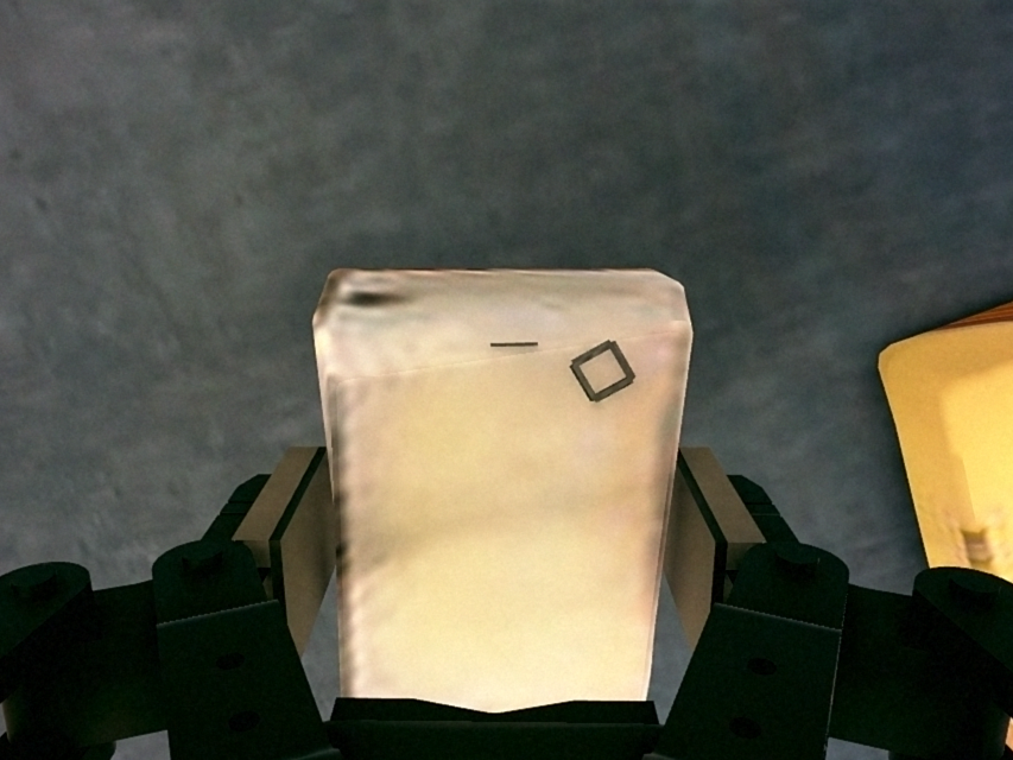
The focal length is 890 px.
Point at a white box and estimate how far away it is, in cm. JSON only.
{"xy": [458, 510], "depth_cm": 14.0}
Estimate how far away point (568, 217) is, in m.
0.210
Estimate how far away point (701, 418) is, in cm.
22.3
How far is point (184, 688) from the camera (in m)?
0.078
